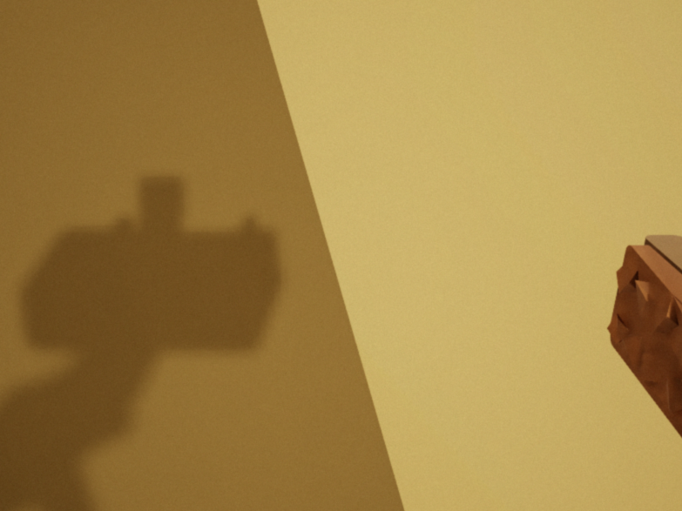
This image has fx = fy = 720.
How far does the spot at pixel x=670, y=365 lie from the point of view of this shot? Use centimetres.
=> Maybe 7.0 cm.
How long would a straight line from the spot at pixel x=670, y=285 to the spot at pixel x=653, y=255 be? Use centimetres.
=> 0.6 cm or so.
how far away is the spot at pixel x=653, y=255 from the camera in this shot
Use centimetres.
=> The spot at pixel x=653, y=255 sits about 7.6 cm away.
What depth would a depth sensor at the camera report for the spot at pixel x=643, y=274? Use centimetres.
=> Its depth is about 7.5 cm.
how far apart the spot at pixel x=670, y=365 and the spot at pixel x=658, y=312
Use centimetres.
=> My estimate is 0.5 cm.
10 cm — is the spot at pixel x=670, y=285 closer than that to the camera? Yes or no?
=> yes
